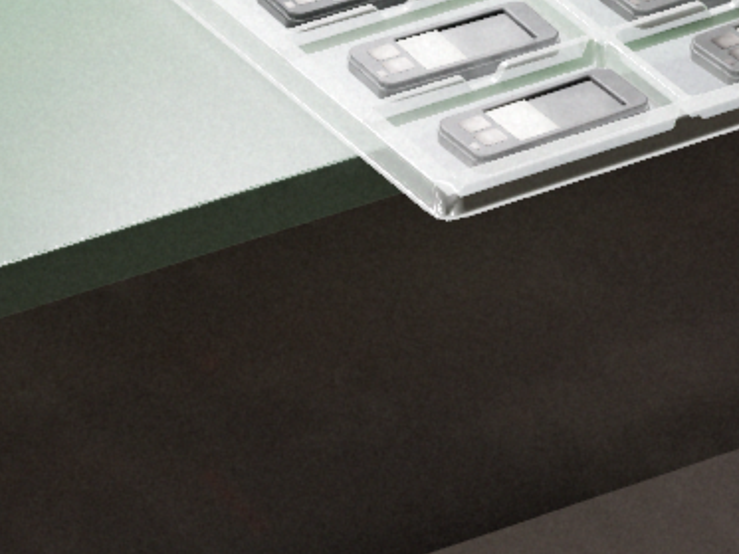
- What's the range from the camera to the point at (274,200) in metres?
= 4.02
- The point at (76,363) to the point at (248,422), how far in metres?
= 0.14
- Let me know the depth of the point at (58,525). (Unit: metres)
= 5.03
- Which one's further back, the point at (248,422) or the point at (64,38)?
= point at (248,422)
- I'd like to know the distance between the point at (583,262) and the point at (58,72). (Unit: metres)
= 1.25
